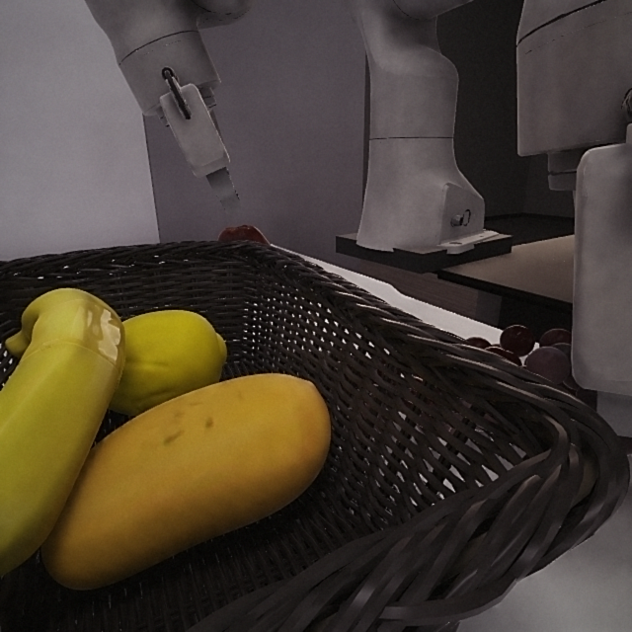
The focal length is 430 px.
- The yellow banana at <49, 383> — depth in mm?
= 154
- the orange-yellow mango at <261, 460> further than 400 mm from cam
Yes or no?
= no
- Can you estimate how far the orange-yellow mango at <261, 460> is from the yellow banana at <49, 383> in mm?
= 81
